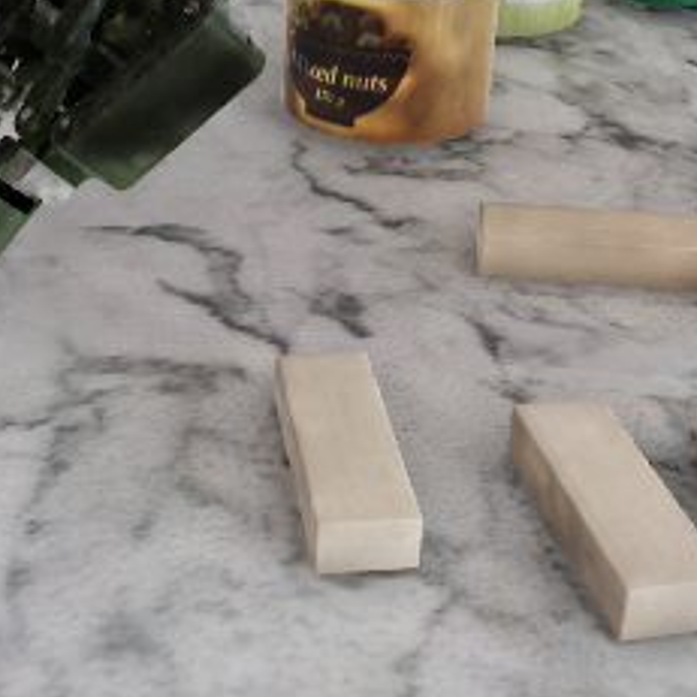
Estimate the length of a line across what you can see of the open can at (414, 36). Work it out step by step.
Physical size ≈ 8.1 cm
Endpoints: (283, 22), (494, 46)
Apparent size = √((494 - 283)² + (46 - 22)²) = 212 px
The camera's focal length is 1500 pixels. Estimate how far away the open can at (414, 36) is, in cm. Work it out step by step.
Depth = focal length × physical size / apparent size = 1500 × 8.1 / 212 = 57.3 cm
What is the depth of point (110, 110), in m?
0.405
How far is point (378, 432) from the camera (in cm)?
38.3
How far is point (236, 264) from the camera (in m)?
0.492
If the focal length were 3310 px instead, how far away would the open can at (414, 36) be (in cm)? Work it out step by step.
Depth = focal length × physical size / apparent size = 3310 × 8.1 / 212 = 126.5 cm
